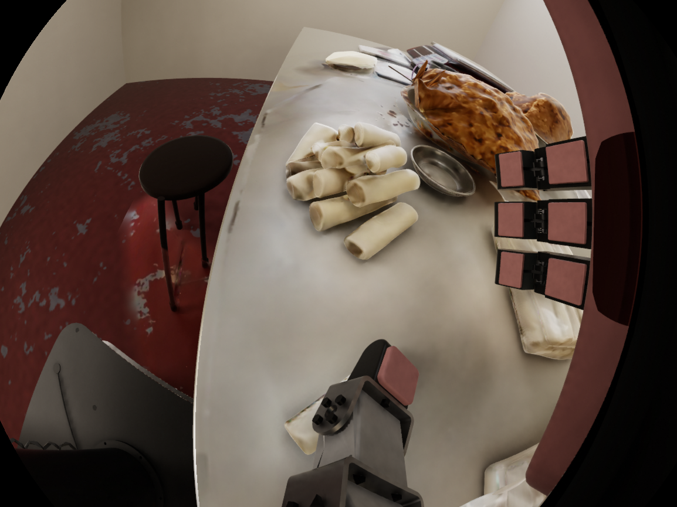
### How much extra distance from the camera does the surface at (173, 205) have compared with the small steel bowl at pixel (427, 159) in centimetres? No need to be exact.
About 61 centimeters

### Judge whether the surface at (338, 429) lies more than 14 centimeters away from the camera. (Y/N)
N

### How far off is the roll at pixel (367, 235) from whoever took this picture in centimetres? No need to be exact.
About 19 centimeters

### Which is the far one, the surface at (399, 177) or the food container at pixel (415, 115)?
The food container at pixel (415, 115)

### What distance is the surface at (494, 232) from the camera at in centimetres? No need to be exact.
About 17 centimeters

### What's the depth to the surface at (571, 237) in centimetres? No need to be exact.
About 11 centimeters

